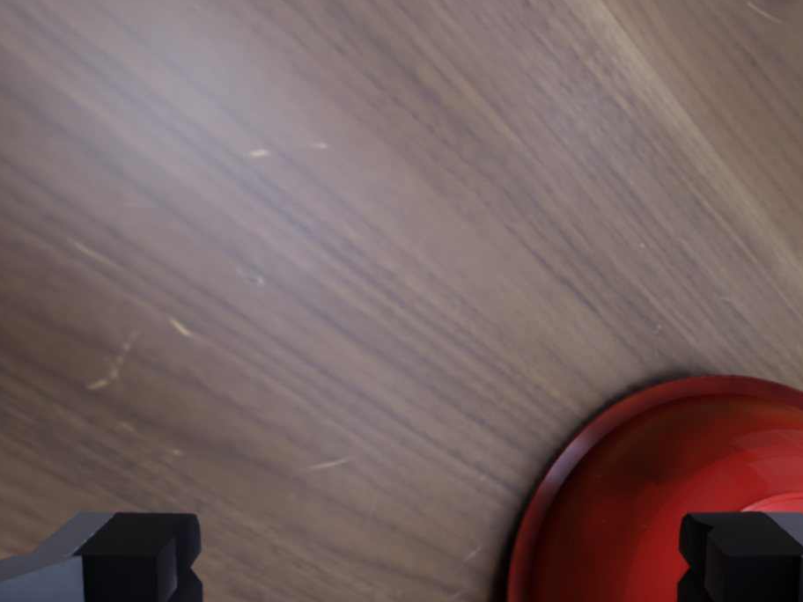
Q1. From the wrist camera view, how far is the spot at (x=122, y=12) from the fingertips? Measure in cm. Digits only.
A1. 17.0

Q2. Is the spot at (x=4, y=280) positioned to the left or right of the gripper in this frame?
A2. left

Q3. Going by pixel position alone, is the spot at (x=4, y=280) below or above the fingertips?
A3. above

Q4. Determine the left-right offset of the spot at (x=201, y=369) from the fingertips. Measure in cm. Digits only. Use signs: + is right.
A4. -6.7

